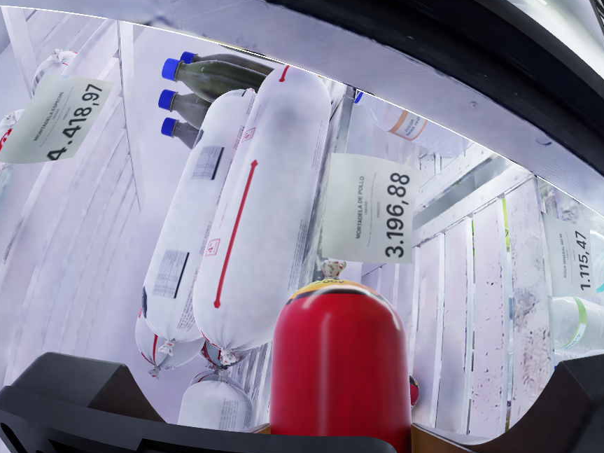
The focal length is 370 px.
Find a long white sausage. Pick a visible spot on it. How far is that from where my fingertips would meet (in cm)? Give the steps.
Where the fingertips would meet: at (338, 433), depth ≈ 14.5 cm
Long white sausage: at (234, 262), depth ≈ 24.5 cm
Forward = object depth - fingertip depth = 24.5 - 14.5 = 10.0 cm
Right of the fingertips ≈ -6.6 cm
Down from the fingertips ≈ -6.8 cm
Straight-line distance = √(forward² + right² + down²) = √(10.0² + (-6.6)² + (-6.8)²) = 13.8 cm
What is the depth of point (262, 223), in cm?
26.0
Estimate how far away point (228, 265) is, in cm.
24.4
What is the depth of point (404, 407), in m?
0.135
